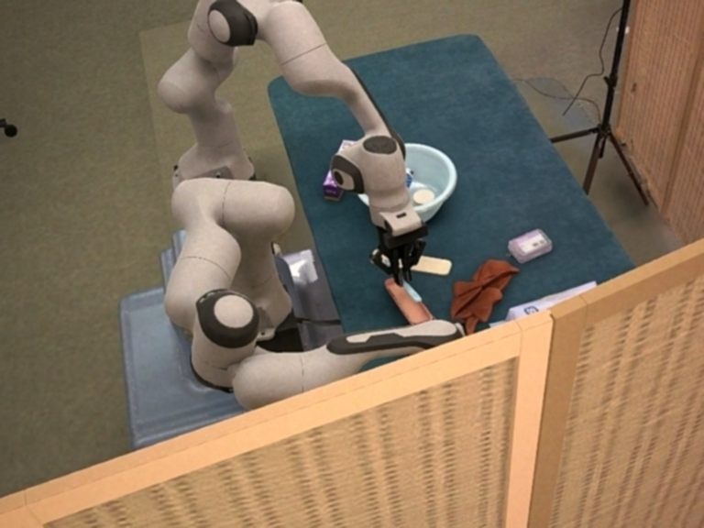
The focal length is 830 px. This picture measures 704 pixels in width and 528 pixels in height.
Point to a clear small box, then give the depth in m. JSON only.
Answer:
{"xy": [530, 241], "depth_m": 1.995}

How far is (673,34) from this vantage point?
9.029 ft

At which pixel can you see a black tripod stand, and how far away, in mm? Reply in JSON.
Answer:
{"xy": [601, 138], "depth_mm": 3060}

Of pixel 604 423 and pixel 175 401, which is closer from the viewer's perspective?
pixel 604 423

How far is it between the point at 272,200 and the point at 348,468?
0.903 m

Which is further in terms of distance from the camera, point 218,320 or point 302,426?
point 218,320

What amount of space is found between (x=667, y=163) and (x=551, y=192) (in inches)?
41.69

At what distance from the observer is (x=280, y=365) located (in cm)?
144.9

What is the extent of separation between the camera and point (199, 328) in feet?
4.753

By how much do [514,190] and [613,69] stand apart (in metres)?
0.998

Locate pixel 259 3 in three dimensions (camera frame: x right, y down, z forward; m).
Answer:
(-0.189, -0.535, 1.711)

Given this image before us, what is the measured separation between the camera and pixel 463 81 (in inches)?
97.92

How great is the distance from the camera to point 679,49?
2.725 meters

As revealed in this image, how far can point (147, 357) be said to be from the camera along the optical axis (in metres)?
2.372

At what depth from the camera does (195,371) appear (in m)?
1.526

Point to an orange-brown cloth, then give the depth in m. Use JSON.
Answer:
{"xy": [469, 306], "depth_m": 1.894}

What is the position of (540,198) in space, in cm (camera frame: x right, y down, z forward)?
(48.0, -16.7, 212.5)

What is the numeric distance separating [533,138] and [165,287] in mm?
1066

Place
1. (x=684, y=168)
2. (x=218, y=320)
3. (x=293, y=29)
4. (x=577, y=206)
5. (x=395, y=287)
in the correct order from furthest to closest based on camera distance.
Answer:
(x=684, y=168)
(x=577, y=206)
(x=395, y=287)
(x=293, y=29)
(x=218, y=320)

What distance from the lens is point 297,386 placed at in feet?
4.728
